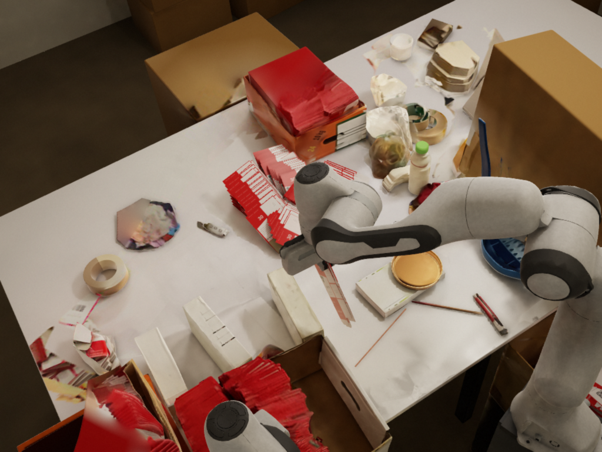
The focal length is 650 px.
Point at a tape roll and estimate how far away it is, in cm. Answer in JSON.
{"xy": [420, 126], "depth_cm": 216.9}
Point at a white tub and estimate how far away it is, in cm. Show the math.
Position in the image: (397, 51)
Endpoints: (401, 33), (401, 60)
Apparent span = 60 − 33 = 27 px
True span ≈ 10.4 cm
Distance = focal length × true span / apparent span = 650 × 10.4 / 27 = 250.4 cm
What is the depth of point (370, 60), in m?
2.529
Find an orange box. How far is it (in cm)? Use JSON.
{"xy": [323, 146], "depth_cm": 216.6}
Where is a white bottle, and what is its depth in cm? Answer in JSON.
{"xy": [415, 180], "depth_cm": 202.0}
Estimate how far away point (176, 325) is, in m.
1.833
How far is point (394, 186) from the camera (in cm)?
209.9
